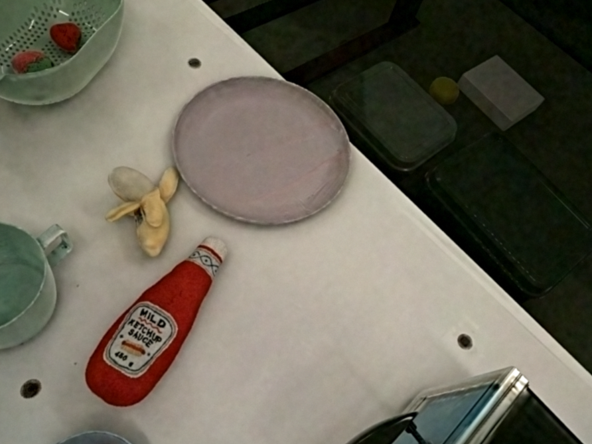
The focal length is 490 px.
[request] What is the depth value of the red strawberry at (71, 31), in m?
[reply] approximately 0.74 metres
[request] Figure out whether the spot at pixel (293, 109) or the green cup at (10, 281) is nearer the camera.
[reply] the green cup at (10, 281)
[request] What's the depth of the red ketchup bottle at (128, 382) in this frame, in m?
[reply] approximately 0.50 metres
[request] How much more depth does the spot at pixel (581, 220) have than the spot at pixel (86, 79), in m?
[reply] approximately 0.65 metres
[request] What's the depth of the pink plate at (251, 135) in this frame, in m?
[reply] approximately 0.76 metres
[request] What's the distance from my viewpoint to the spot at pixel (460, 443), in m?
[reply] approximately 0.39 metres
